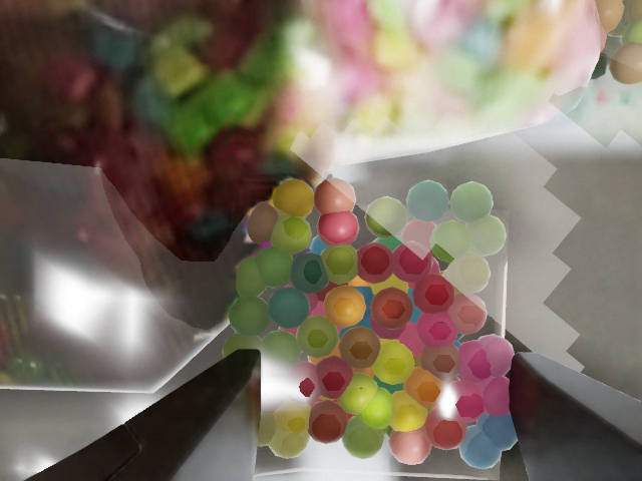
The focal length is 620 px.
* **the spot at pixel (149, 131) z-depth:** 9.9 centimeters
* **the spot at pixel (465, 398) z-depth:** 10.8 centimeters
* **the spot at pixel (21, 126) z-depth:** 9.9 centimeters
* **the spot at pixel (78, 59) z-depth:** 9.8 centimeters
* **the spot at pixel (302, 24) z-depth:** 10.2 centimeters
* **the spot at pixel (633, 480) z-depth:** 7.0 centimeters
